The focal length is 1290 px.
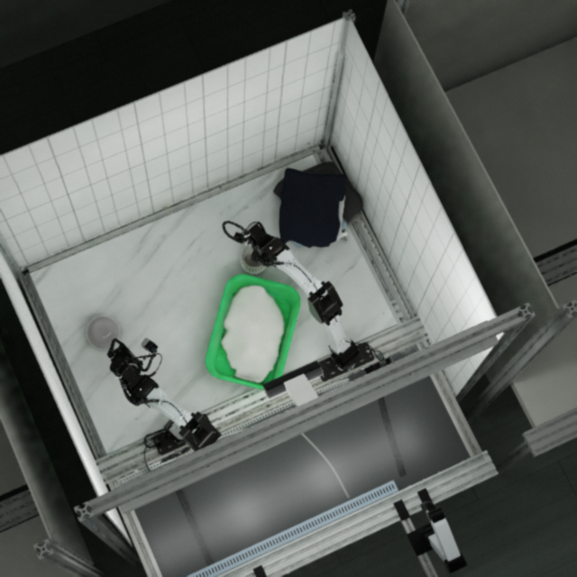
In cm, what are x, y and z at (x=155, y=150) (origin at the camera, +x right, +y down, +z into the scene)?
(-42.1, -43.8, 406.9)

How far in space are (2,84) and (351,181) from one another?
5.699 ft

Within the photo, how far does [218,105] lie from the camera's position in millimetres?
3955

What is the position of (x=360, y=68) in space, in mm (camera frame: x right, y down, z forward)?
(216, -664, 3874)

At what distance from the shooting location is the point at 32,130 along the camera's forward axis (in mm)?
5443

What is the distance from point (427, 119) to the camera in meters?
3.946

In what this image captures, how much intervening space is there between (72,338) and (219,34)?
1.788 meters

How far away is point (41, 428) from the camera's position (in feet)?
16.728

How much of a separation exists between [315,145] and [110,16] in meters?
1.376

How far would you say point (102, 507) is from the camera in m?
3.291

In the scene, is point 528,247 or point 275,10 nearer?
point 528,247

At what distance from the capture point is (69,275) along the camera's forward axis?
448.7cm

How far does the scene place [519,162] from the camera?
4666 mm

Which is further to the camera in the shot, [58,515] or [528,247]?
[528,247]

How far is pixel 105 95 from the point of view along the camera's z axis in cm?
550.0

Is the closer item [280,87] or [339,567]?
[280,87]

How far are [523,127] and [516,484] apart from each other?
1.427 metres
